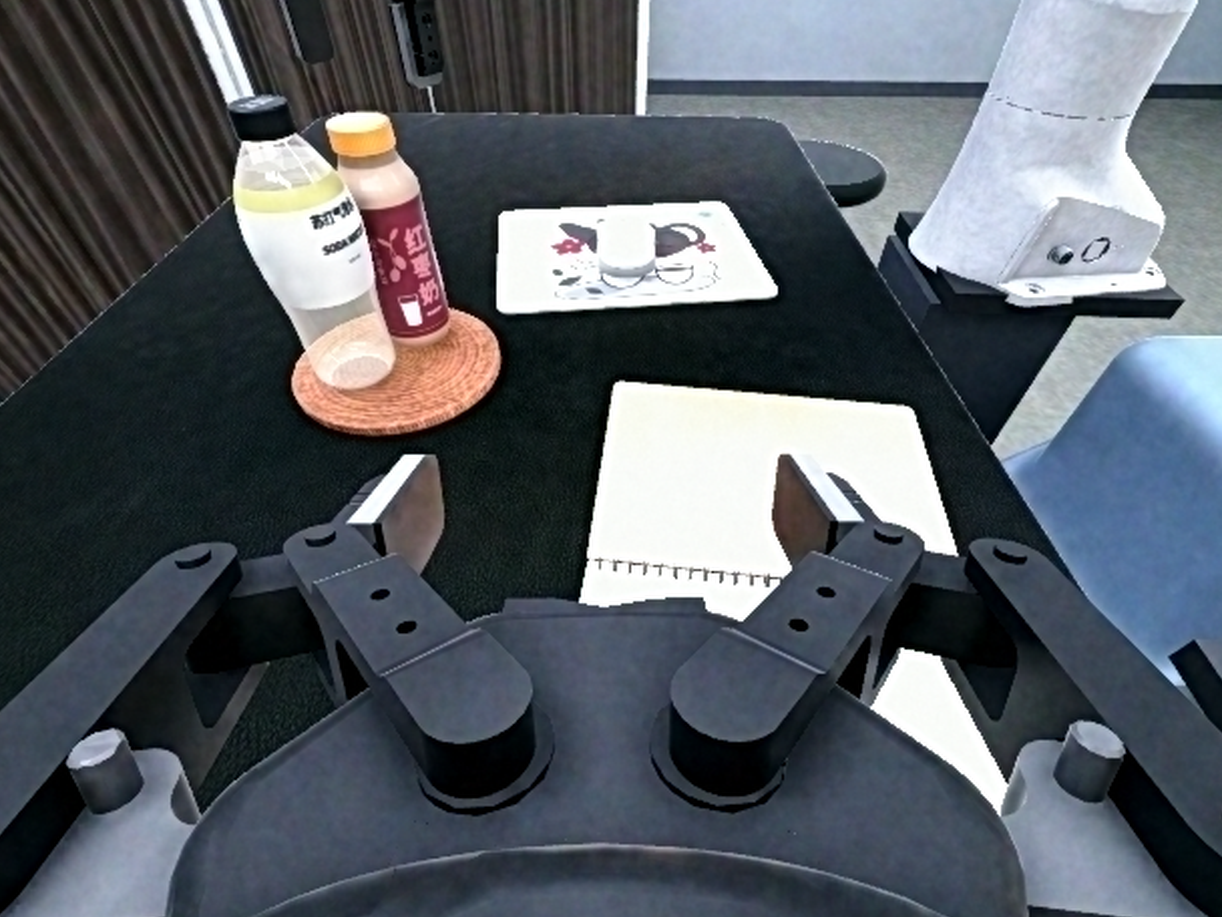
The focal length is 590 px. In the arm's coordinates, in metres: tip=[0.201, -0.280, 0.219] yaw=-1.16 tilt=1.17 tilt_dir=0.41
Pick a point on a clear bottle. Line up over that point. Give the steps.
Clear bottle: pixel (338, 308)
Spot straight below the gripper: (609, 716)
Error right in the picture ≈ -0.176 m
Error up in the picture ≈ 0.228 m
Picture right, in the arm's axes = (cos(yaw), sin(yaw)) = (cos(-1.16), sin(-1.16)) = (0.399, -0.917)
Picture up, in the arm's axes = (-sin(yaw), cos(yaw)) = (0.917, 0.399)
Move = error right × picture right + error up × picture up = -0.176 × (0.399, -0.917) + 0.228 × (0.917, 0.399) = (0.139, 0.252) m
Goal = tip + move = (0.201, -0.280) + (0.139, 0.252) = (0.340, -0.028) m
Length of the move = √(0.139² + 0.252²) = 0.288 m
Already lined up (within 0.02 m)? 0.288 ≥ 0.02, so no
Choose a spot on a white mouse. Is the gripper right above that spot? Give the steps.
White mouse: pixel (624, 254)
Spot straight below the gripper: (609, 716)
Error right in the picture ≈ 0.011 m
Error up in the picture ≈ 0.409 m
Picture right, in the arm's axes = (cos(yaw), sin(yaw)) = (cos(-1.16), sin(-1.16)) = (0.399, -0.917)
Picture up, in the arm's axes = (-sin(yaw), cos(yaw)) = (0.917, 0.399)
Move = error right × picture right + error up × picture up = 0.011 × (0.399, -0.917) + 0.409 × (0.917, 0.399) = (0.379, 0.153) m
Goal = tip + move = (0.201, -0.280) + (0.379, 0.153) = (0.580, -0.127) m
Length of the move = √(0.379² + 0.153²) = 0.409 m
Lined up (within 0.02 m)? 0.409 ≥ 0.02, so no
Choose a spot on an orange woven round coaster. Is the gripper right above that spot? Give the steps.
Orange woven round coaster: pixel (467, 348)
Spot straight below the gripper: (609, 716)
Error right in the picture ≈ -0.116 m
Error up in the picture ≈ 0.286 m
Picture right, in the arm's axes = (cos(yaw), sin(yaw)) = (cos(-1.16), sin(-1.16)) = (0.399, -0.917)
Picture up, in the arm's axes = (-sin(yaw), cos(yaw)) = (0.917, 0.399)
Move = error right × picture right + error up × picture up = -0.116 × (0.399, -0.917) + 0.286 × (0.917, 0.399) = (0.216, 0.220) m
Goal = tip + move = (0.201, -0.280) + (0.216, 0.220) = (0.417, -0.060) m
Length of the move = √(0.216² + 0.220²) = 0.308 m
Lined up (within 0.02 m)? 0.308 ≥ 0.02, so no
